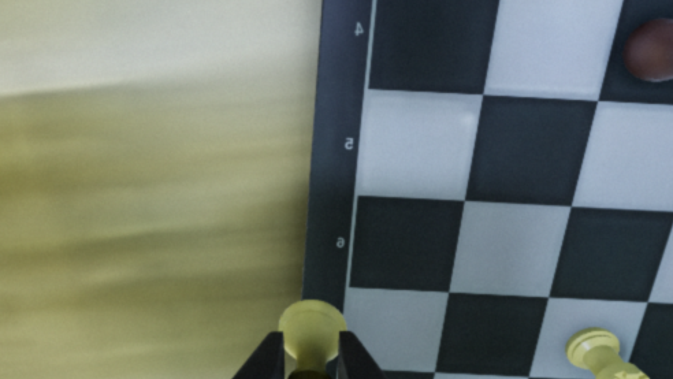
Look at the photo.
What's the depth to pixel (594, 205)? 6.9 inches
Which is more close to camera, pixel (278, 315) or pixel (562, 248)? pixel (562, 248)
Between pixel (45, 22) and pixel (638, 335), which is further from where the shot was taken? pixel (638, 335)
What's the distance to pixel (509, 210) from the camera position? 6.9 inches
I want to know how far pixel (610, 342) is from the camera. 7.5 inches
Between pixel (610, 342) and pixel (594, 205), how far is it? 2.1 inches
